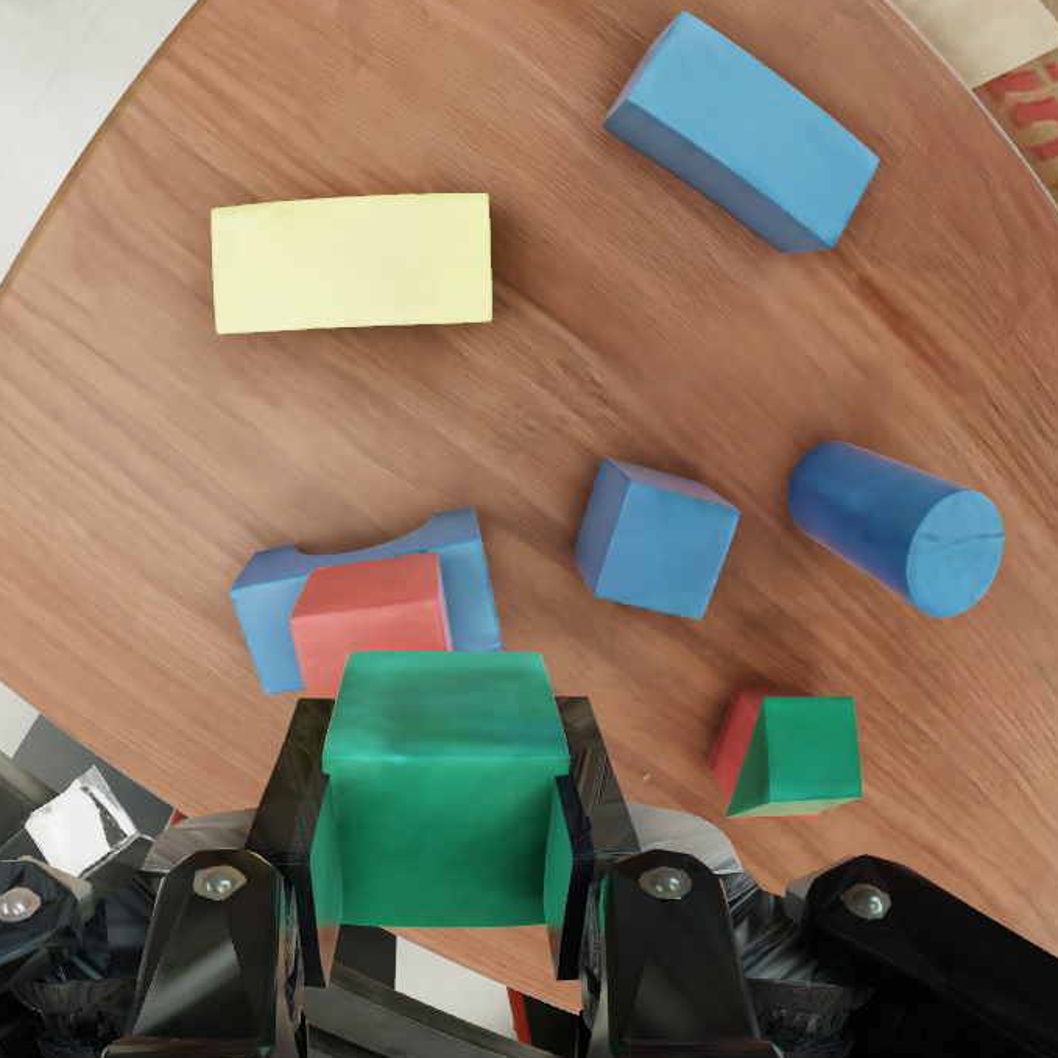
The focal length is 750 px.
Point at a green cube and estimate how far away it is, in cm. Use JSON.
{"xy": [466, 754], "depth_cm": 8.4}
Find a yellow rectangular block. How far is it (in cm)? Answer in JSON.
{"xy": [407, 262], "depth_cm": 15.2}
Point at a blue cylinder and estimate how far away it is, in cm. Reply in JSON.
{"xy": [831, 500], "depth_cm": 17.2}
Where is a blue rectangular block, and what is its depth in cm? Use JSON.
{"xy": [708, 92], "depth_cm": 14.4}
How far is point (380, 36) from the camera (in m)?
0.17
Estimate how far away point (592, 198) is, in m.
0.18
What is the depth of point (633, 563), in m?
0.17
